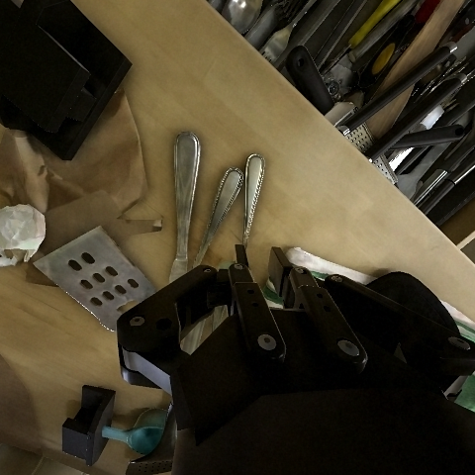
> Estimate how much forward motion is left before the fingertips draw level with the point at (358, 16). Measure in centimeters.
Approx. 24.6 centimeters.
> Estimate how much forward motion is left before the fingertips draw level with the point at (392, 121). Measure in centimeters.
Approx. 20.0 centimeters.
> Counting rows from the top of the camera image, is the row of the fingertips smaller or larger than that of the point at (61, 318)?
Smaller.
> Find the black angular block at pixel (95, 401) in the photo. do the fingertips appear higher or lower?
Higher.
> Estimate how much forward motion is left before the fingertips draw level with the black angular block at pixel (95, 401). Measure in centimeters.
Approx. 4.4 centimeters.
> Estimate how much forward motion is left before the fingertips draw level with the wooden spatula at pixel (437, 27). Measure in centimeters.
Approx. 19.1 centimeters.
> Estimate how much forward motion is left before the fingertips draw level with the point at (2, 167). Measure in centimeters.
Approx. 5.2 centimeters.
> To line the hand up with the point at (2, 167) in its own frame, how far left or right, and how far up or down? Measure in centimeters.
Left 23.7 centimeters, up 6.5 centimeters.
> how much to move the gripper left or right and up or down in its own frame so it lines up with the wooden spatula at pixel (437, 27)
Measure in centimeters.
Right 23.5 centimeters, up 22.5 centimeters.
